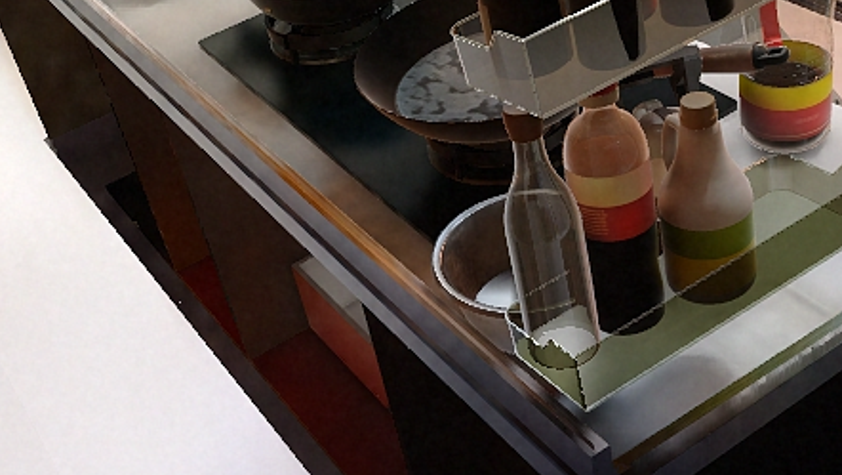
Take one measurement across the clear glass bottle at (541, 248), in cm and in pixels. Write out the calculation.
True span ≈ 6.4 cm
Edge pixels: (510, 255), (584, 240)
Span in pixels = √((584 - 510)² + (255 - 240)²) = 76 px
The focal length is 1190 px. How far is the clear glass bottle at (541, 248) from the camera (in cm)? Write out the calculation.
Distance from the camera = focal length · true span / span in pixels = 1190 · 6.4 / 76 = 100.2 cm
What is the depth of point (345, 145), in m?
1.58
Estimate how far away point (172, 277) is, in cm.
277.2
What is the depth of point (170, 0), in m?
2.08
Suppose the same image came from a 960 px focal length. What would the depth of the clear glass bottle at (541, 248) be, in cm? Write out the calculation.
Distance from the camera = focal length · true span / span in pixels = 960 · 6.4 / 76 = 80.8 cm
